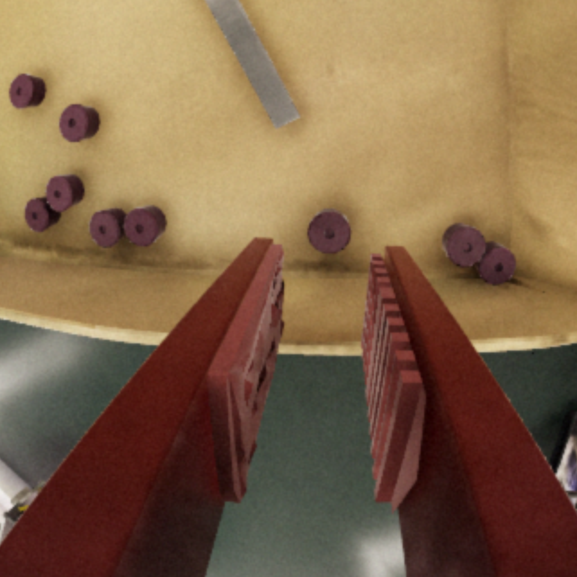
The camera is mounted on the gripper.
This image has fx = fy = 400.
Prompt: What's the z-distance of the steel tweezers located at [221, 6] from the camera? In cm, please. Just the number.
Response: 9.9

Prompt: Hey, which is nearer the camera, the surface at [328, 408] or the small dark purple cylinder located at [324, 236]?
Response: small dark purple cylinder located at [324, 236]

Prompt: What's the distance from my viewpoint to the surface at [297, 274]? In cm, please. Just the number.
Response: 13.3

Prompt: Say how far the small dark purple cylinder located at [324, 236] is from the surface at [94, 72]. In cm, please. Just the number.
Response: 9.9

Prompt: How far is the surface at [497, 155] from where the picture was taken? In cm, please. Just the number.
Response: 11.0

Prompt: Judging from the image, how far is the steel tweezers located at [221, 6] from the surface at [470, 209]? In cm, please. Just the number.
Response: 10.2

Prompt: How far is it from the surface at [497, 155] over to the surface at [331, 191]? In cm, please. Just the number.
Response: 5.5

